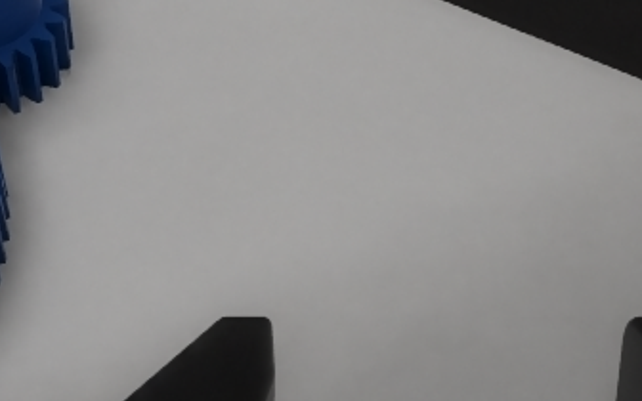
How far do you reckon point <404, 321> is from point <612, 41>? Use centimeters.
6.3

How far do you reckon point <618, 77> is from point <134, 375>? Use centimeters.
8.0

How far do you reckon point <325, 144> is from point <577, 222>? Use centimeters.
3.5

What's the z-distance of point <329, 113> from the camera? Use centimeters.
19.0

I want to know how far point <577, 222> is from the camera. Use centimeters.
18.4

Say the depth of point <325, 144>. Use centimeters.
18.7

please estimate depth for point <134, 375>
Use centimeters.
16.8

